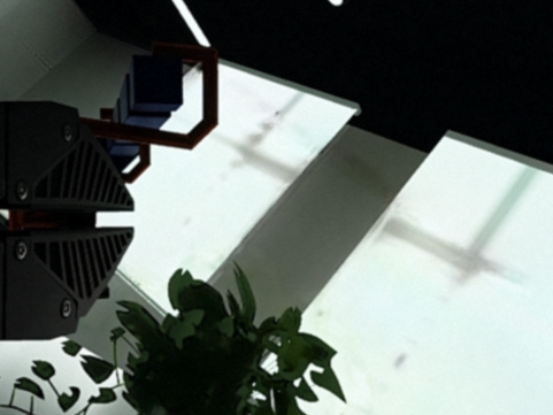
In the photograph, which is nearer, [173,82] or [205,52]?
[173,82]

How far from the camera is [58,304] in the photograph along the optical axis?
157 millimetres

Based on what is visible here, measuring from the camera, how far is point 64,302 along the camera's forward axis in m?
0.16

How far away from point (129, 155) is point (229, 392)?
0.54 metres

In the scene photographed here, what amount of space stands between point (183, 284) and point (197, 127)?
0.65 metres

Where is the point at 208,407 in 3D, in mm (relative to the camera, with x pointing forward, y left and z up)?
(824, 97, -288)

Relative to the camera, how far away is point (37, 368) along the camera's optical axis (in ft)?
2.48

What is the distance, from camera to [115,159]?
375mm

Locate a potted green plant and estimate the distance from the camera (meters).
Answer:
(191, 364), 0.851 meters

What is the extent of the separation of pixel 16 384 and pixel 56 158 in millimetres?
687

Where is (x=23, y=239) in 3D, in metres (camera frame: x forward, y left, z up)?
(0.141, 0.061, -0.008)

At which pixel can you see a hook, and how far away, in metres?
(205, 52), 0.223 metres

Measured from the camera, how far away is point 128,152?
356mm

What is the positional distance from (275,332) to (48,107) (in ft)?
2.94

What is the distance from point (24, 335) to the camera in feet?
0.46

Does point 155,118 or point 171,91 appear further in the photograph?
point 155,118

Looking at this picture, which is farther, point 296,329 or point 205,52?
point 296,329

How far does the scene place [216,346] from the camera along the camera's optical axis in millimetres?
880

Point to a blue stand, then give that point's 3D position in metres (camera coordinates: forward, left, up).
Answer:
[148, 102], at (0.199, 0.045, 0.037)

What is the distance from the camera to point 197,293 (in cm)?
88.9
